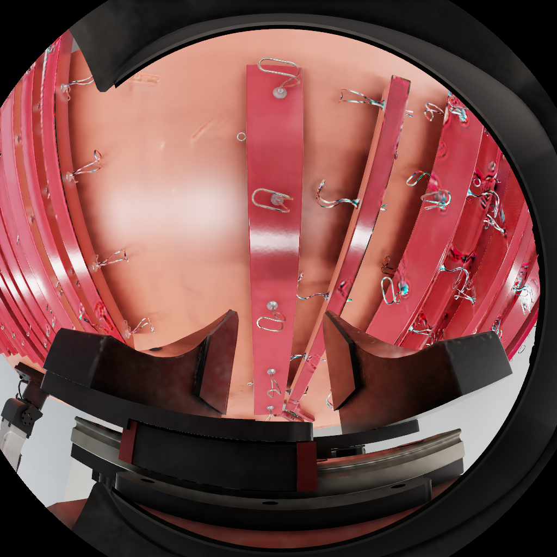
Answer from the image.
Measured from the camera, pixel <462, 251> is 0.197 metres away.
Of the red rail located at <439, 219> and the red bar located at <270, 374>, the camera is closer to the red rail.
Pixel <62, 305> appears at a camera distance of 0.160 metres.
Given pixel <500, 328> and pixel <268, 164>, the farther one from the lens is pixel <500, 328>.
